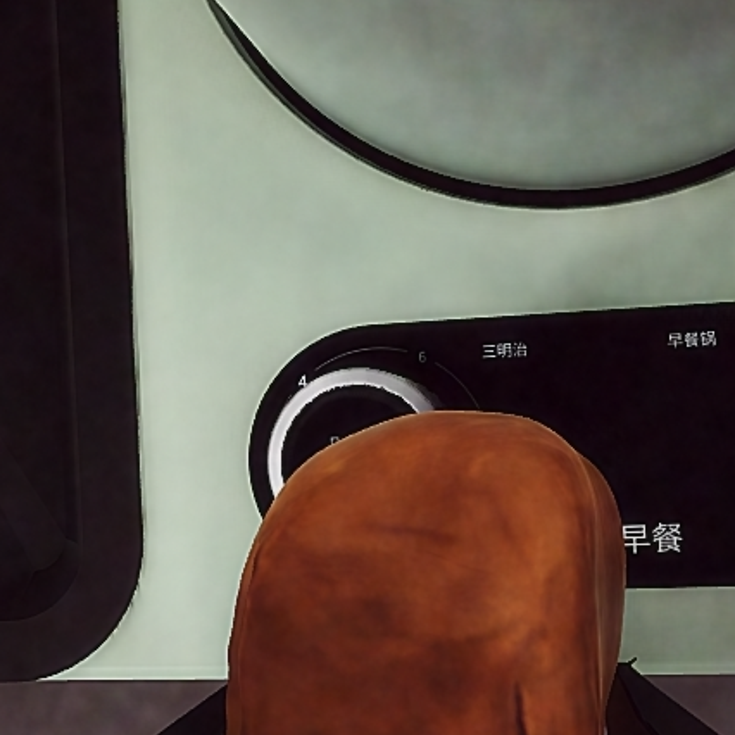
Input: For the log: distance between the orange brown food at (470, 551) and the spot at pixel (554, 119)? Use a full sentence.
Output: As the crow flies, the orange brown food at (470, 551) to the spot at pixel (554, 119) is 6.8 cm.
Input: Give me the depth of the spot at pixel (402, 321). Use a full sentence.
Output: The spot at pixel (402, 321) has a depth from the camera of 17.5 cm.
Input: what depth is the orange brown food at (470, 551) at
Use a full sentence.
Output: As far as I can tell, the orange brown food at (470, 551) is 9.7 cm from the camera.
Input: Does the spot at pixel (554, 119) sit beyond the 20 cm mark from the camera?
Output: No
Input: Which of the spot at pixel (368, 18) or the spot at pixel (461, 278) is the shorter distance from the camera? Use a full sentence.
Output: Of the spot at pixel (368, 18) and the spot at pixel (461, 278), the one in front from the camera's view is the spot at pixel (368, 18).
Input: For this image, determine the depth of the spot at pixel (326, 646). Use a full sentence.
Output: As far as I can tell, the spot at pixel (326, 646) is 9.6 cm from the camera.
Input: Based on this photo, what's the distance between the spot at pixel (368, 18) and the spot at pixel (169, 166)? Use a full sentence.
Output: Going straight from the spot at pixel (368, 18) to the spot at pixel (169, 166) covers 8.6 cm.
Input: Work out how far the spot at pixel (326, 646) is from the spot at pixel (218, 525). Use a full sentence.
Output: A straight line from the spot at pixel (326, 646) to the spot at pixel (218, 525) would be 8.6 cm long.
